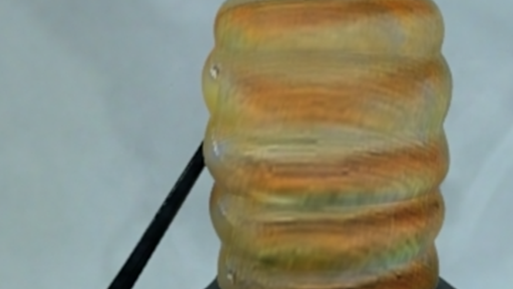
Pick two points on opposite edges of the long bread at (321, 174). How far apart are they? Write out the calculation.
True size ≈ 6.2 cm
Edges: (211, 177), (448, 171)
Apparent size = √((448 - 211)² + (177 - 171)²) = 237 px
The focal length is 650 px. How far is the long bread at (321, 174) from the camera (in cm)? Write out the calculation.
Depth = focal length × true size / apparent size = 650 × 6.2 / 237 = 17.0 cm
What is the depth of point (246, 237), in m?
0.17
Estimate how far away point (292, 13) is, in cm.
15.3
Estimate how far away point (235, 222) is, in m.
0.17
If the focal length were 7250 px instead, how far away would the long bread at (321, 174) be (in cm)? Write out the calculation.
Depth = focal length × true size / apparent size = 7250 × 6.2 / 237 = 189.7 cm
